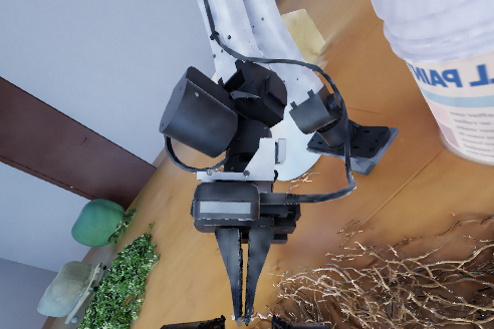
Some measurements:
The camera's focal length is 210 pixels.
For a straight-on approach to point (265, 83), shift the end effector 17 millimetres to the right and 244 millimetres up.
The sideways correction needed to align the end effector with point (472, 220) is 367 millimetres to the right.
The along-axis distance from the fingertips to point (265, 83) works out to 55 millimetres.
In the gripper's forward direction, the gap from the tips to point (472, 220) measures 178 millimetres.
